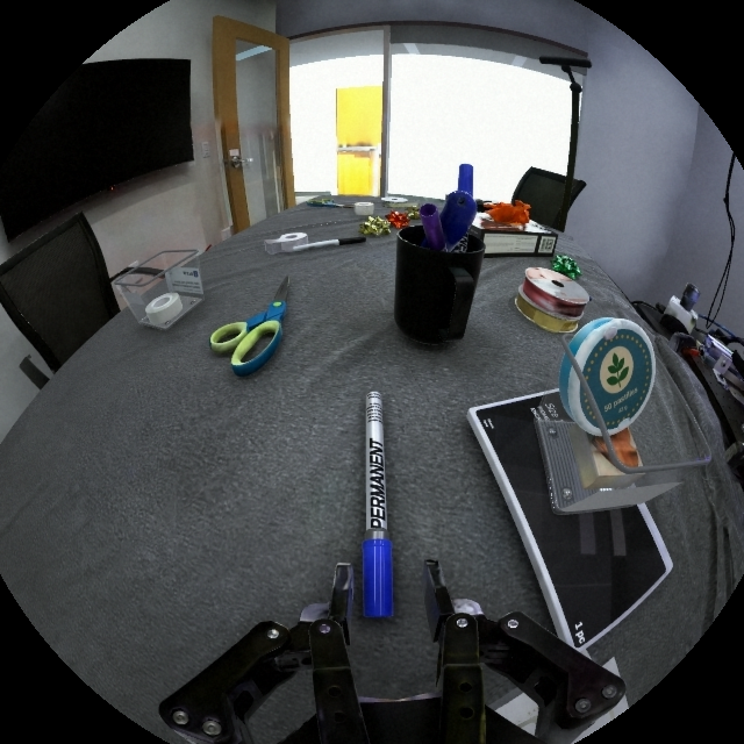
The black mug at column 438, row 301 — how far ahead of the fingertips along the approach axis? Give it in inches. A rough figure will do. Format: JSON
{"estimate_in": 5}

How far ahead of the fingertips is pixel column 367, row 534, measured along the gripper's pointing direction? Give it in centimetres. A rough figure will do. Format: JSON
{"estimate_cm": 3}

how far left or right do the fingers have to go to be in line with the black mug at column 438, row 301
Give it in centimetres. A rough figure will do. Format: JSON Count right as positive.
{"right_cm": 5}

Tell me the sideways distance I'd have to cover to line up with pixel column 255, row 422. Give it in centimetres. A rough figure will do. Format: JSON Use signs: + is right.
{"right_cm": -10}

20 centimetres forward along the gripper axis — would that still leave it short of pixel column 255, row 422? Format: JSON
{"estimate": false}

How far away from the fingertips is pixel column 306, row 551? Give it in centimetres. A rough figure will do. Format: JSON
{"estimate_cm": 6}

